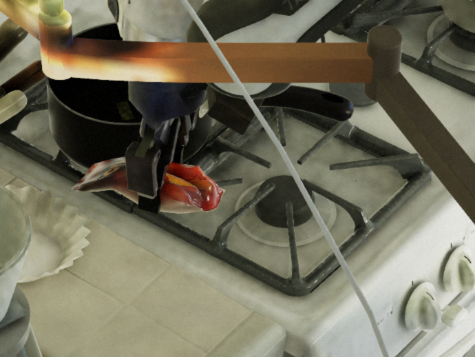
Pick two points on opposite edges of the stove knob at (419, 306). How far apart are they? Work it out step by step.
Actual span: about 3.8 cm
Edge pixels: (405, 308), (439, 304)
Span in the image = sqrt((439 - 405)^2 + (308 - 304)^2) = 34 px
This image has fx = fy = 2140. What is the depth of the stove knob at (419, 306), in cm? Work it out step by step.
Depth = focal length * actual span / span in the image = 2140 * 3.8 / 34 = 239.2 cm
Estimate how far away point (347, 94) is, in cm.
251.4
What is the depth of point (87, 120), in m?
2.324
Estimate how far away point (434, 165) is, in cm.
153.5
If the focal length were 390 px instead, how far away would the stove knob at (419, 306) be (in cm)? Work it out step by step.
Depth = focal length * actual span / span in the image = 390 * 3.8 / 34 = 43.6 cm
